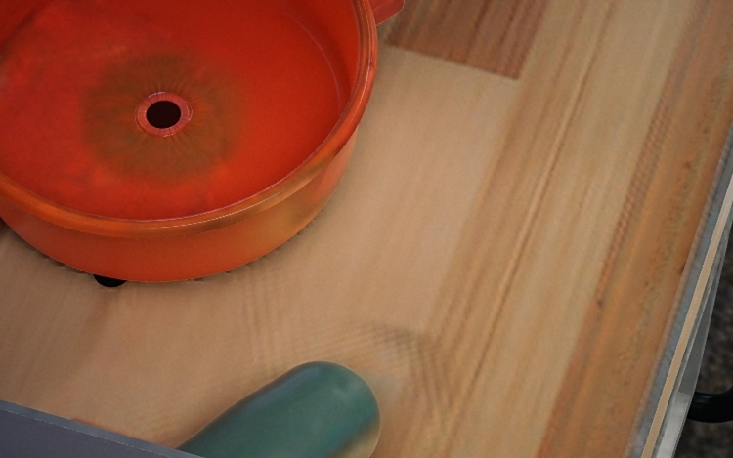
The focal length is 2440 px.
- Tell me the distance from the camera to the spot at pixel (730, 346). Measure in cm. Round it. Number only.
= 110
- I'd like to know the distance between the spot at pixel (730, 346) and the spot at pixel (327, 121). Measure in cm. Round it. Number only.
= 61
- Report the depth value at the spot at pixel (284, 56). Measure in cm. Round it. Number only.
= 53
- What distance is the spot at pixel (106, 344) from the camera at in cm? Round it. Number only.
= 49
